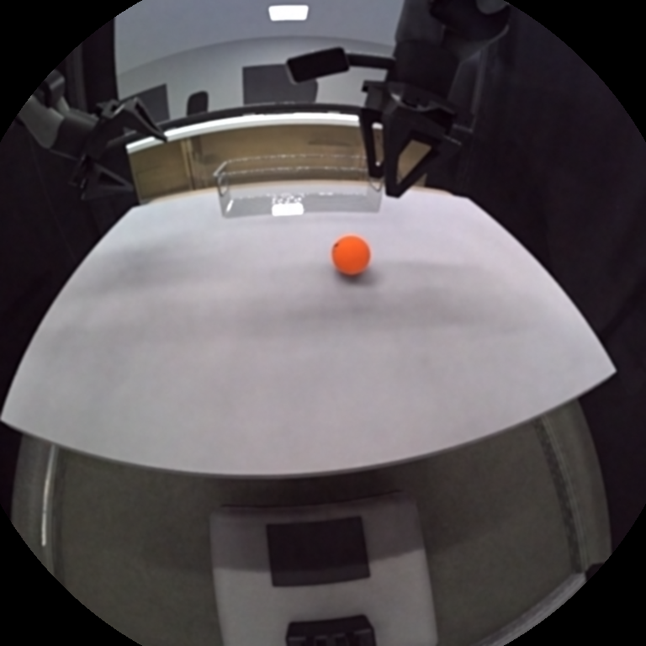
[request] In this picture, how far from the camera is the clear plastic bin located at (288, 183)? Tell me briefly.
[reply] Close to 0.323 m.
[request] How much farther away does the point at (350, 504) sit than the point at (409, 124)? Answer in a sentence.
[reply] My estimate is 0.322 m.
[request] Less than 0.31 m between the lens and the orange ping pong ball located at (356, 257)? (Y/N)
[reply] Y
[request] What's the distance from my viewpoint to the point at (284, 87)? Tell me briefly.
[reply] About 1.282 m.
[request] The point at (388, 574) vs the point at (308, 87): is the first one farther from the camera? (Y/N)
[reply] N
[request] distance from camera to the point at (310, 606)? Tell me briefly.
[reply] Roughly 0.280 m.
